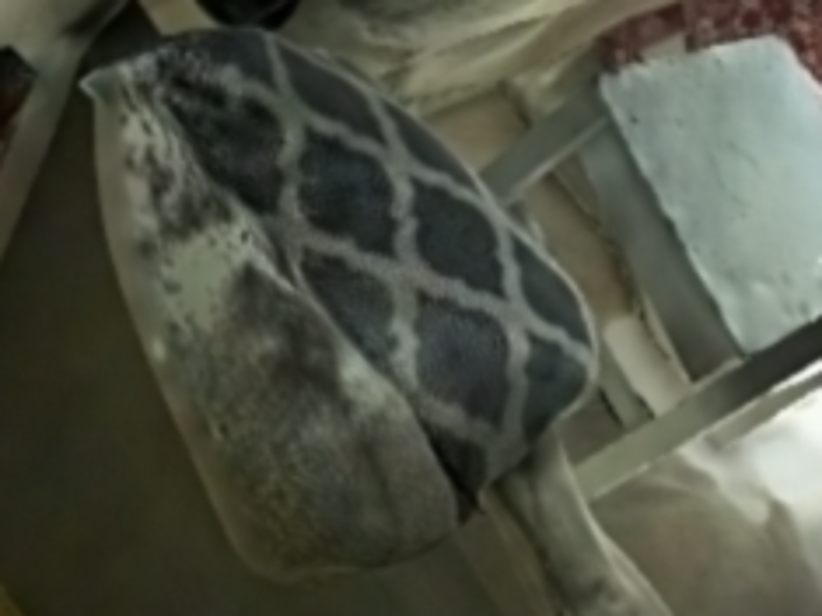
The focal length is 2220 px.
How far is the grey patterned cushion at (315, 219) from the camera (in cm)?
156.6
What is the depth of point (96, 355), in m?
1.81
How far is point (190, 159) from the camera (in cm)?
151.8
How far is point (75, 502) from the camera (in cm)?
191.4
